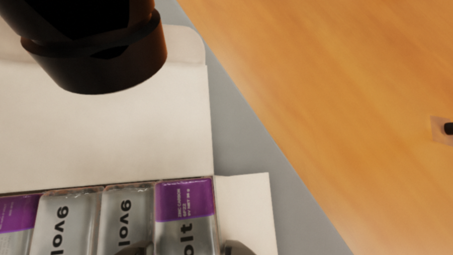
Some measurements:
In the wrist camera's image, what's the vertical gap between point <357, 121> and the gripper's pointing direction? 5.3 centimetres up.
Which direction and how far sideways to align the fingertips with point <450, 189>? 19.5 centimetres right.
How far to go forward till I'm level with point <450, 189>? Roughly 6.5 centimetres.
